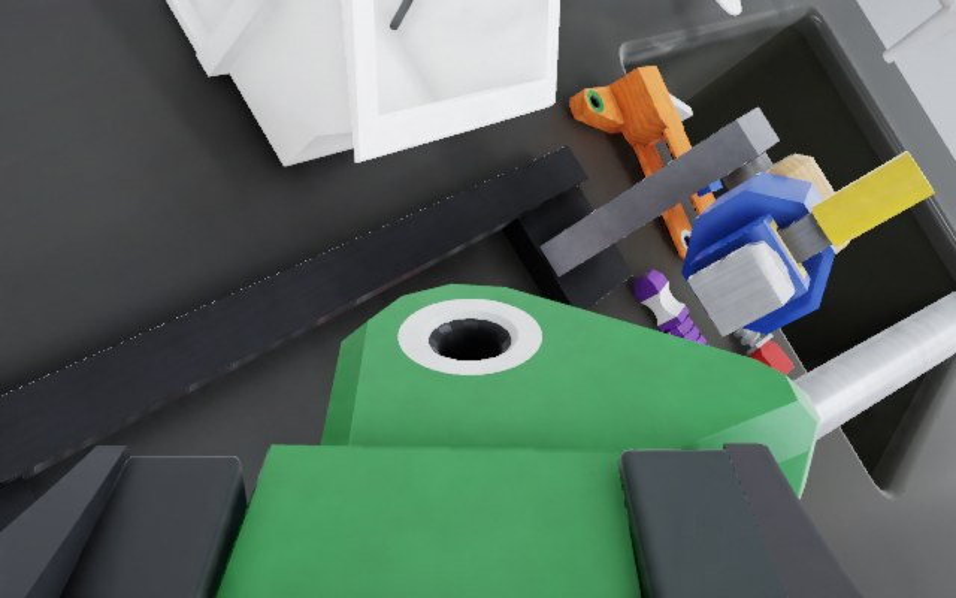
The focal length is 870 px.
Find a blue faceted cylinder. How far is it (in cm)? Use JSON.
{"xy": [722, 251], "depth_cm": 31.8}
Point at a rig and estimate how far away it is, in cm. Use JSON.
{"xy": [592, 260], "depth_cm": 50.9}
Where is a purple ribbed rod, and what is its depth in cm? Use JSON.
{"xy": [649, 286], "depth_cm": 54.2}
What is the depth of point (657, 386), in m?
0.104
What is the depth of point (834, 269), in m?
1.128
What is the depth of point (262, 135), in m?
0.408
